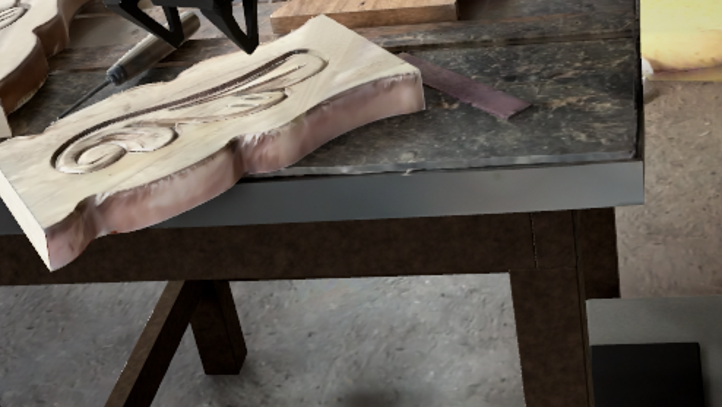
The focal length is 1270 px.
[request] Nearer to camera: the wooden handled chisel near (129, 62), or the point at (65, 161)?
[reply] The point at (65, 161).
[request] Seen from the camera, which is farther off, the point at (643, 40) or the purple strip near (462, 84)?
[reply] The point at (643, 40).
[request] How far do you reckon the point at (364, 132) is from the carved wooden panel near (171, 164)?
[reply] About 16.9 centimeters.
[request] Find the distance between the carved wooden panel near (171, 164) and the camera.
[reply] About 101.7 centimeters.
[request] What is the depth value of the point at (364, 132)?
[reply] About 108.4 centimeters.
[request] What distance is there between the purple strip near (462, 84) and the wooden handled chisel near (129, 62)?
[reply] About 32.9 centimeters.
